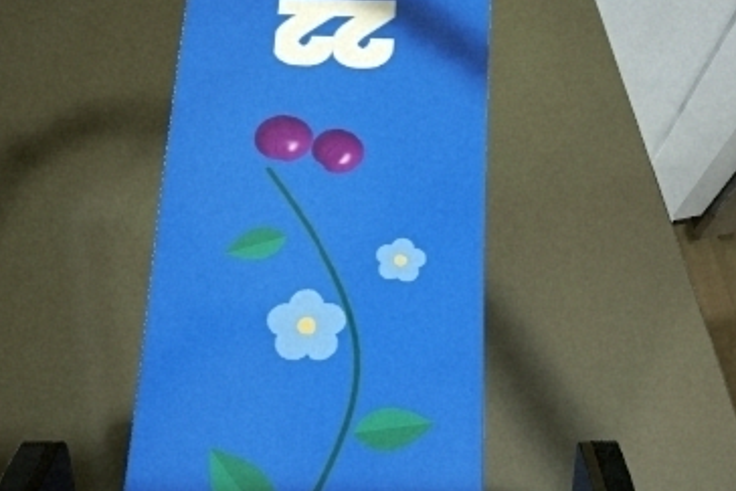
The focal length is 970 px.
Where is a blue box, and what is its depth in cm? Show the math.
Location: (348, 340)
Endpoints: (151, 271), (482, 275)
Apparent size = √((482 − 151)² + (275 − 271)²) = 331 px
Real size ≈ 5.5 cm
Distance = focal length × real size ÷ apparent size = 970 × 5.5 ÷ 331 = 16.1 cm
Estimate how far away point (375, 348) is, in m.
0.155
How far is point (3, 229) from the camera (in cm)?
34.7
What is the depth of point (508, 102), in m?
0.359
